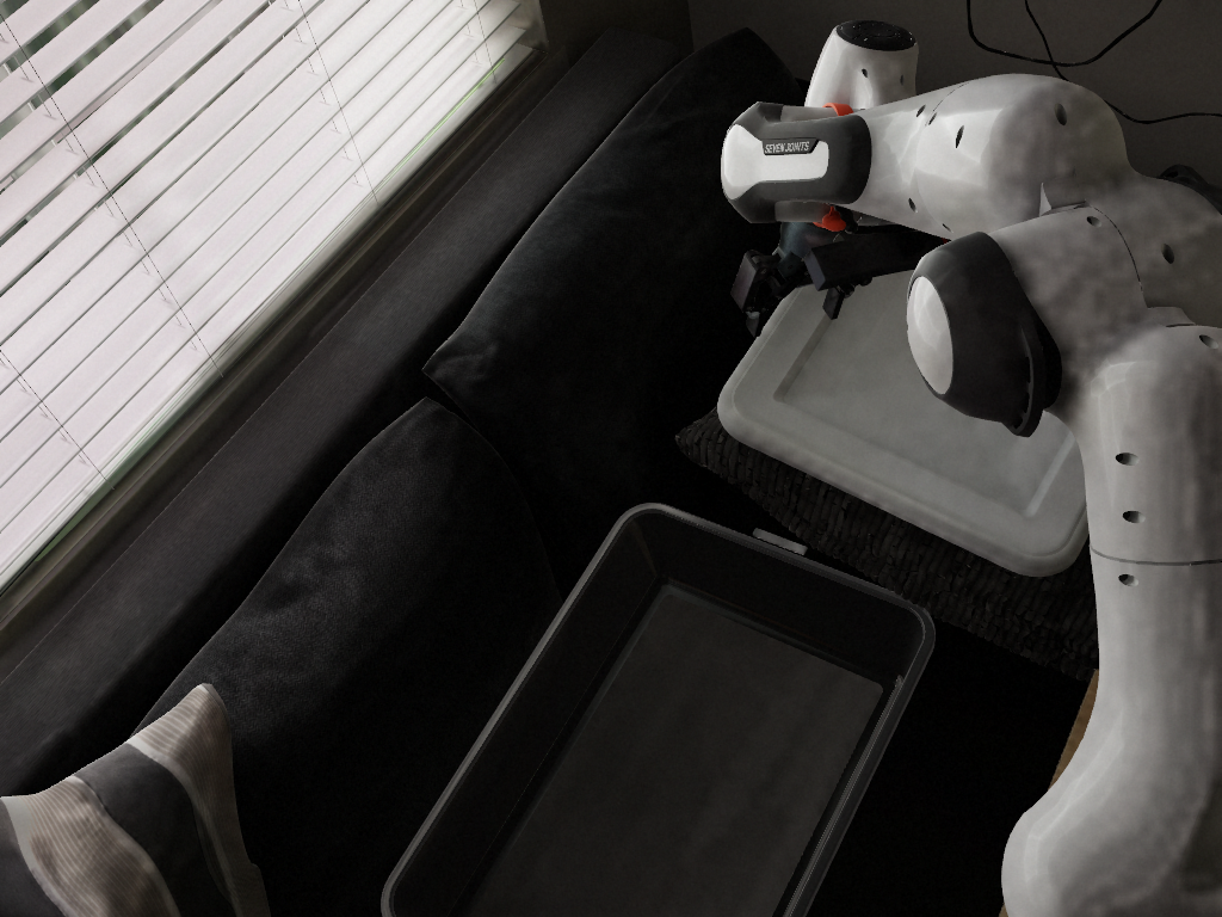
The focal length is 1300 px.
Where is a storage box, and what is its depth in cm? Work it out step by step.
Position in the image: (733, 801)
Edges: (507, 691), (837, 849)
Apparent size = √((837 − 507)² + (849 − 691)²) = 366 px
Actual size ≈ 40.6 cm
Depth = focal length × actual size ÷ apparent size = 1300 × 40.6 ÷ 366 = 144.2 cm
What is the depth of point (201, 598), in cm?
136.2
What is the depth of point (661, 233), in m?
1.556
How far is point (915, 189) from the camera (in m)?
0.864
